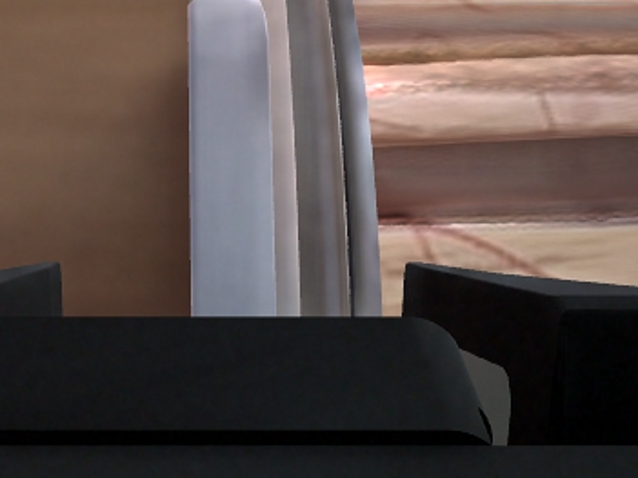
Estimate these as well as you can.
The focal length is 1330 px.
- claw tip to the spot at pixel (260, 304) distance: 1.5 centimeters
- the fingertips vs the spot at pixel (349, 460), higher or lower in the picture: higher
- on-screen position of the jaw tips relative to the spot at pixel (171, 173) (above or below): below
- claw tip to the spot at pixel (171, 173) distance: 5.8 centimeters
